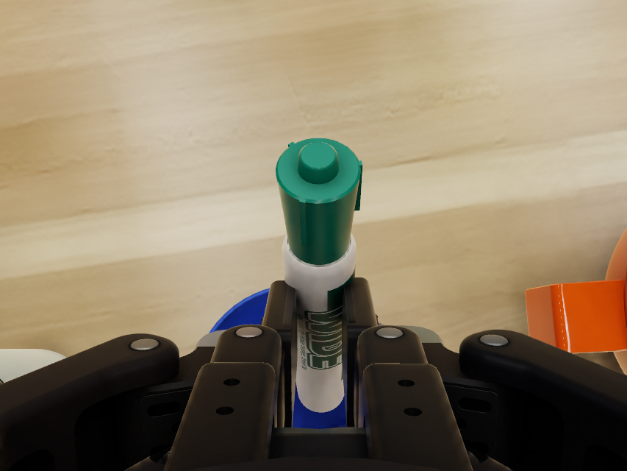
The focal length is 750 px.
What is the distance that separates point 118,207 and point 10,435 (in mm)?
279

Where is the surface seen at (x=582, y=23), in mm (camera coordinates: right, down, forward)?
(139, -109, 384)

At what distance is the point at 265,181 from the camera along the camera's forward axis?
0.378 meters

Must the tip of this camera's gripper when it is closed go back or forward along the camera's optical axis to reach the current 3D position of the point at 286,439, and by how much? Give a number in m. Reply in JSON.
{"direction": "back", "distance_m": 0.079}

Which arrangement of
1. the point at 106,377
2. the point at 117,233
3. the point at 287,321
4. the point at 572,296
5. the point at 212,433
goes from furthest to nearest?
the point at 117,233 > the point at 572,296 > the point at 287,321 > the point at 106,377 > the point at 212,433

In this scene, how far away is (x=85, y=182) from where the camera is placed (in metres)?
0.380

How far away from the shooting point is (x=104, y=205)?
37.9 centimetres

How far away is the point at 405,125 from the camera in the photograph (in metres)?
0.380

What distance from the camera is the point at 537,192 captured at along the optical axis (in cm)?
37.4

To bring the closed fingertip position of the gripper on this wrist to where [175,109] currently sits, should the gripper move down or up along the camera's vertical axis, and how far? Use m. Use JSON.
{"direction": "up", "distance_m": 0.085}

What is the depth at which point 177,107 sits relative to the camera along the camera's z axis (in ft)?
1.260

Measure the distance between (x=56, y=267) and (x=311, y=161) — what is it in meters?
0.266

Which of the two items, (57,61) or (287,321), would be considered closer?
(287,321)

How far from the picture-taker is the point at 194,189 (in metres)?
0.379

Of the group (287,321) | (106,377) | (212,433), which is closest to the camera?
(212,433)

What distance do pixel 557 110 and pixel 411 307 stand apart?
4.91 inches

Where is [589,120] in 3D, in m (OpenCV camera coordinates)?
(0.140, -0.058, 0.378)

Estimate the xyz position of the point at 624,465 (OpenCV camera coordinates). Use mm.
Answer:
(51, 37, 121)

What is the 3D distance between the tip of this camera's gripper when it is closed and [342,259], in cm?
2.5

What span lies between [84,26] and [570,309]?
27.7 cm

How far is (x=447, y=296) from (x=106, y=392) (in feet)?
0.872

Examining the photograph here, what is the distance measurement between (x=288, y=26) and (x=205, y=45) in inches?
1.74

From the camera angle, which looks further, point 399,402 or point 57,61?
point 57,61

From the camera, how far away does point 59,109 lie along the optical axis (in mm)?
385

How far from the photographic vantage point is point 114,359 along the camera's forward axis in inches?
5.02

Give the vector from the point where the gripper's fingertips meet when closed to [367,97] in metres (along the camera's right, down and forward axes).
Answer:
(0.026, -0.091, 0.197)
